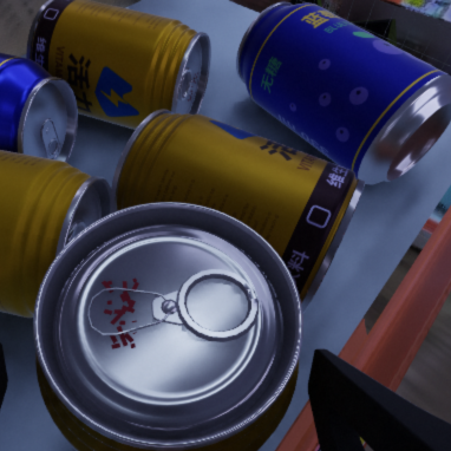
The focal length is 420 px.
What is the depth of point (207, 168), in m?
0.163
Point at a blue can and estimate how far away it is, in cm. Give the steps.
Position in the image: (281, 56)
Edge pixels: (240, 40), (434, 143)
Size in pixels = √((434 − 240)² + (143 − 40)²) = 220 px
Actual size ≈ 12.7 cm
Depth = focal length × actual size ÷ size in pixels = 420 × 12.7 ÷ 220 = 24.2 cm
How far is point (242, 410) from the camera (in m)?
0.086
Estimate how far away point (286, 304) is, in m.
0.098
